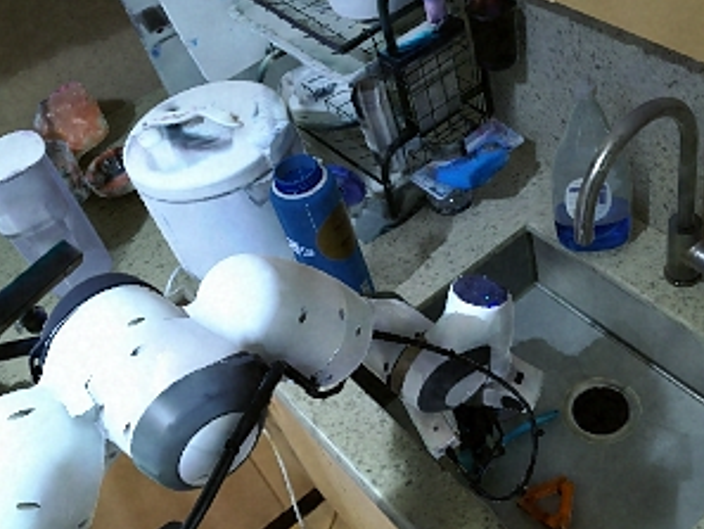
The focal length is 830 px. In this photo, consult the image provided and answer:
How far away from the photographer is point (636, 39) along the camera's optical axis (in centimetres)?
106.5

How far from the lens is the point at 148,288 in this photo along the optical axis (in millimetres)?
752

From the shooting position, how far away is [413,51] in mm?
1195

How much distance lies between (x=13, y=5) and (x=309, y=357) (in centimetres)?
123.5

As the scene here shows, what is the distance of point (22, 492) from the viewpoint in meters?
0.635

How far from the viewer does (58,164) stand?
1613 millimetres

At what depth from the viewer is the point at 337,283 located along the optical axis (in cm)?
79.3

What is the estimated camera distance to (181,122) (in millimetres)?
1290

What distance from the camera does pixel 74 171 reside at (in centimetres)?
164.8

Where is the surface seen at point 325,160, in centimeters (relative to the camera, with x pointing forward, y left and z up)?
(150.9, 4.1, 18.6)

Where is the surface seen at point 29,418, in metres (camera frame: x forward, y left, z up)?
(0.646, 0.231, -0.113)

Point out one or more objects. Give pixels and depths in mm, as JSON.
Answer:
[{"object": "blue water bottle", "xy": [314, 195], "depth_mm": 1125}, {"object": "dish rack", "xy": [299, 3], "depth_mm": 1483}, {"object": "plastic container", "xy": [5, 164], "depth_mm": 1348}]

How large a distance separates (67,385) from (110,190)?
1.016 meters
